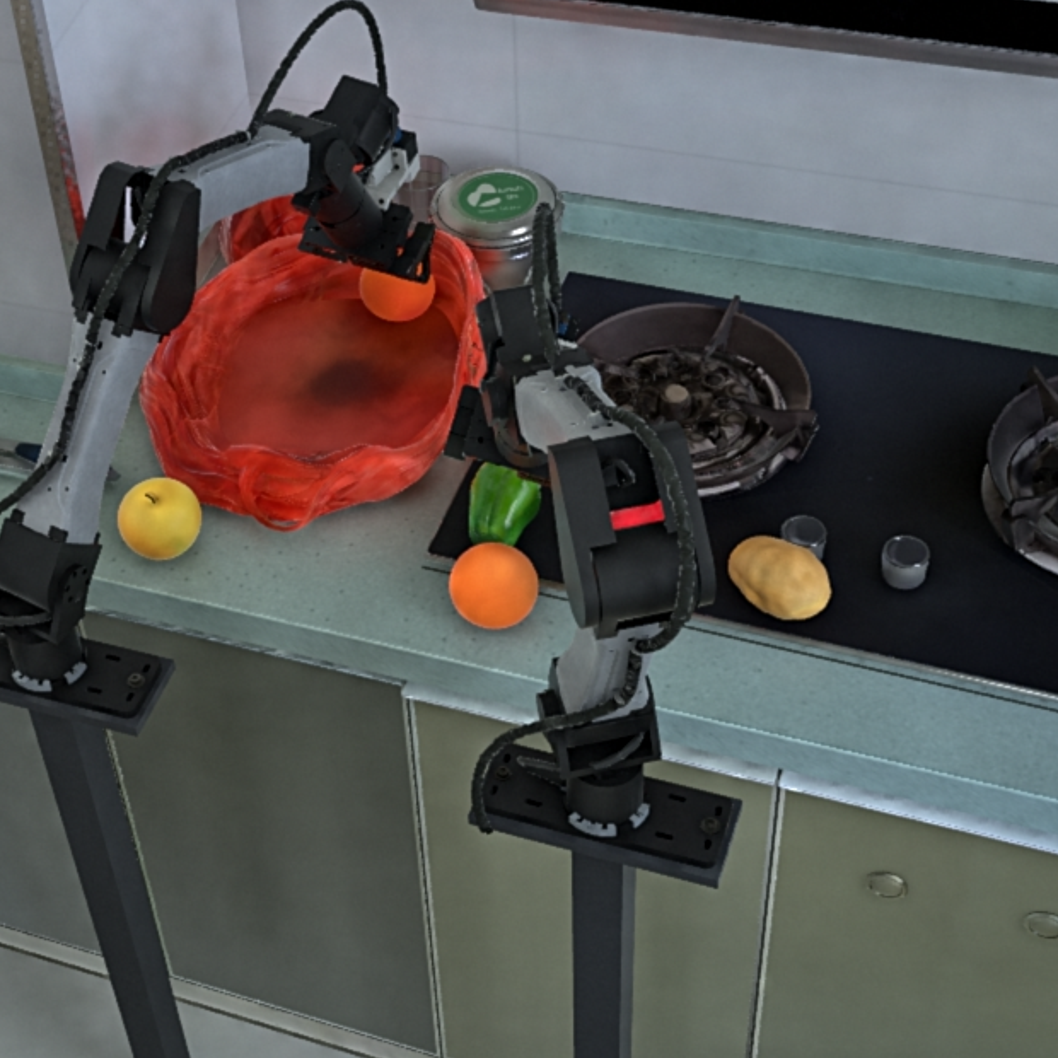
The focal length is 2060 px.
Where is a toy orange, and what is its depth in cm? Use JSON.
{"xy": [480, 586], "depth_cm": 182.7}
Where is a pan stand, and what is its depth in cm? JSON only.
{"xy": [611, 342], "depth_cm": 206.2}
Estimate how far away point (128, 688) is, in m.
1.844
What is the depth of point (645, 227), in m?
2.229
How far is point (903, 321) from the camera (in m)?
2.109
